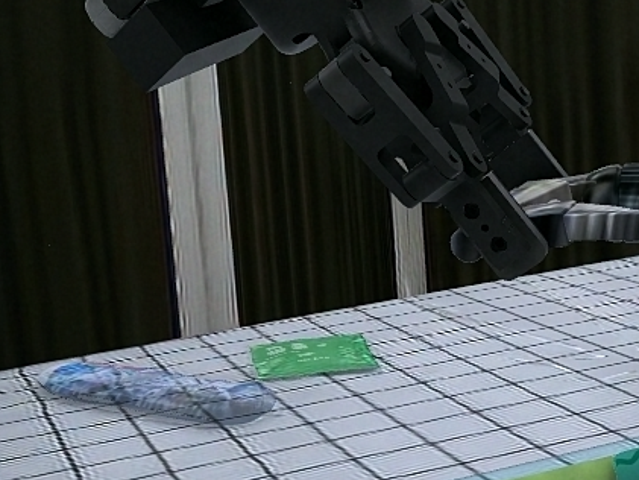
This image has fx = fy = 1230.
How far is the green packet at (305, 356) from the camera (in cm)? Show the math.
True size ≈ 8.8 cm
Endpoints: (252, 362), (370, 349)
Size in the image = √((370 - 252)² + (362 - 349)²) = 119 px
Distance = focal length × true size / size in the image = 1230 × 8.8 / 119 = 91.0 cm
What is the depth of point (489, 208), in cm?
45.2
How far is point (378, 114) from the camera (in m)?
0.433
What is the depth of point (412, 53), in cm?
46.7
